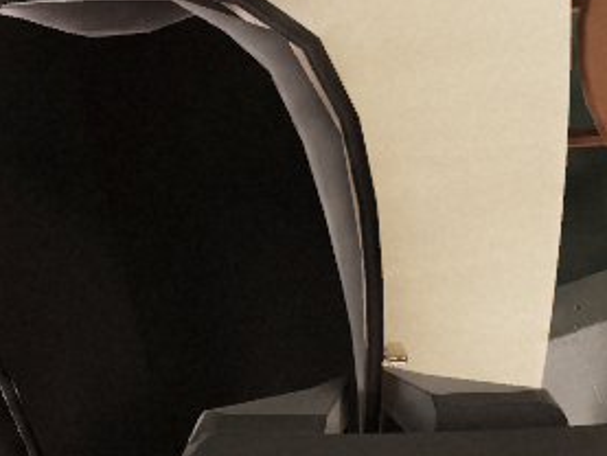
(1) Tell me how far it is between pixel column 575, row 312 and pixel column 336, row 196. Measure in cm.
Solution: Roughly 86 cm.
(2) need distance pixel column 331, row 99 to pixel column 47, row 400
Measure in cm.
Solution: Roughly 11 cm.
(3) What is the true 3D distance from pixel column 156, row 69 to pixel column 257, row 123 (cm)?
Solution: Roughly 5 cm.
